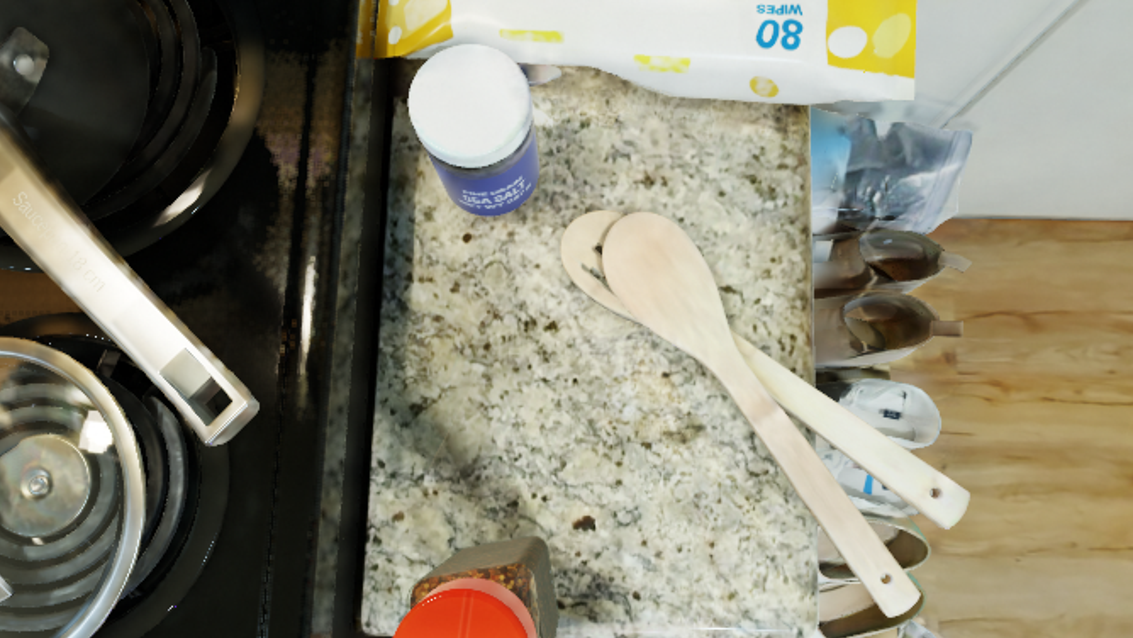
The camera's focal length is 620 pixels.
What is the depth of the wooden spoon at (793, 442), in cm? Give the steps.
Real span ≈ 29.6 cm
Endpoints: (617, 222), (918, 598)
Span in pixels = √((918 - 617)² + (598 - 222)²) = 482 px
Distance from the camera = focal length · real span / span in pixels = 620 · 29.6 / 482 = 38.1 cm
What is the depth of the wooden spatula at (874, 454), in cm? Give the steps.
Real span ≈ 15.2 cm
Endpoints: (751, 369), (962, 515)
Span in pixels = √((962 - 751)² + (515 - 369)²) = 257 px
Distance from the camera = focal length · real span / span in pixels = 620 · 15.2 / 257 = 36.7 cm
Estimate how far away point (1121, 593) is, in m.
1.195
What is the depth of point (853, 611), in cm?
74.7
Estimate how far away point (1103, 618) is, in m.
1.189
